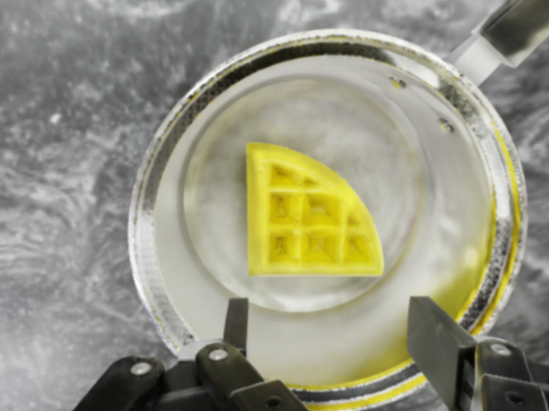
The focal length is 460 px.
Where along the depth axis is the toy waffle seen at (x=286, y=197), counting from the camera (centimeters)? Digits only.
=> 26.5
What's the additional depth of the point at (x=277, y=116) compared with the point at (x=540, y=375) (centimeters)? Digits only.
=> 16.8
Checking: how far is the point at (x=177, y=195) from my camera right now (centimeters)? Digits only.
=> 27.9
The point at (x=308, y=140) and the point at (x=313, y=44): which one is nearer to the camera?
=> point at (x=313, y=44)
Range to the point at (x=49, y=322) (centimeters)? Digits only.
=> 30.5
